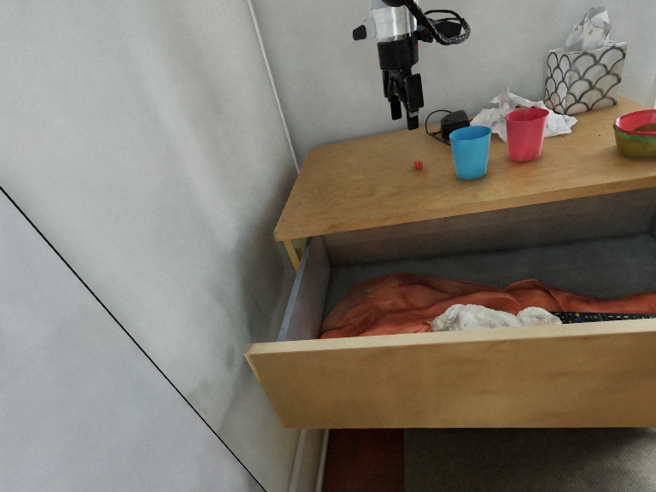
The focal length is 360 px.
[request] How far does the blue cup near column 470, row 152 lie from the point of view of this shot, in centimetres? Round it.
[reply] 68
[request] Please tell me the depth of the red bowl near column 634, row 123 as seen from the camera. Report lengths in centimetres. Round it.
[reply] 68
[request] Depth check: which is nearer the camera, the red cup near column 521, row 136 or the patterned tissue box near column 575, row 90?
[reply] red cup
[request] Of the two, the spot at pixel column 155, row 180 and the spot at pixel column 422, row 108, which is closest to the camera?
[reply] spot at pixel column 155, row 180
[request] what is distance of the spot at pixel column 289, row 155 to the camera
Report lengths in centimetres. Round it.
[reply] 115
